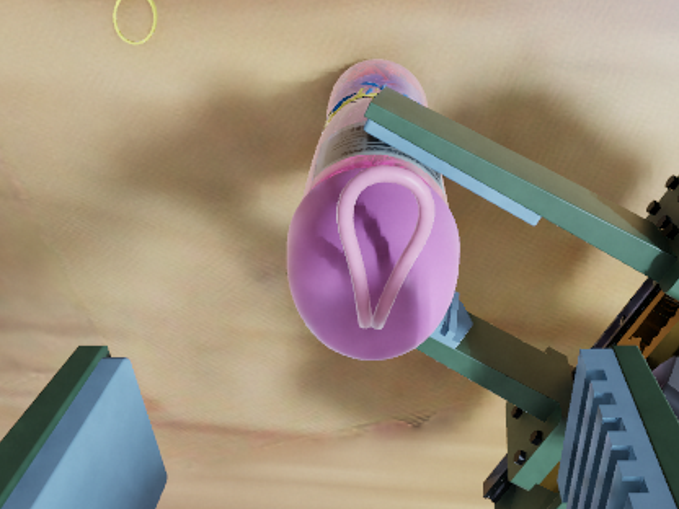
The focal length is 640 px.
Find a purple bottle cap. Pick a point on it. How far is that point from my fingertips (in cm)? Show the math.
Where the fingertips would meet: pixel (362, 420), depth: about 8.5 cm
Purple bottle cap: pixel (353, 243), depth: about 10.3 cm
Ahead = object depth - fingertip depth = 10.3 - 8.5 = 1.8 cm
Right of the fingertips: about -0.3 cm
Down from the fingertips: about -2.5 cm
Distance = sqrt(ahead^2 + right^2 + down^2) = sqrt(1.8^2 + (-0.3)^2 + (-2.5)^2) = 3.1 cm
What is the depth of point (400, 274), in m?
0.107
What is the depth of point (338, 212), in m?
0.099
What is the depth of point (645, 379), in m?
0.073
